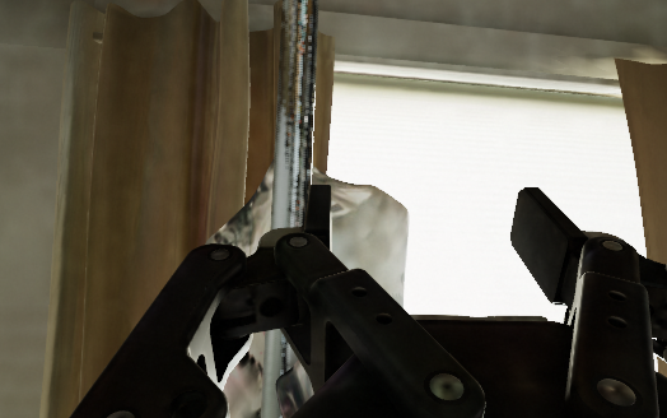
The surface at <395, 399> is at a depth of 7.5 cm.
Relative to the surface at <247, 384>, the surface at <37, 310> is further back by 86.0 cm.
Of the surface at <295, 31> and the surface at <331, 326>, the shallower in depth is the surface at <331, 326>.
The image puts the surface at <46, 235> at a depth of 121.8 cm.
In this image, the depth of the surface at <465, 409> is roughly 6.9 cm.
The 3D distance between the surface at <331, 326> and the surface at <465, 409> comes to 3.5 cm.
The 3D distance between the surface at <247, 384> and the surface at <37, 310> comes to 109.6 cm.
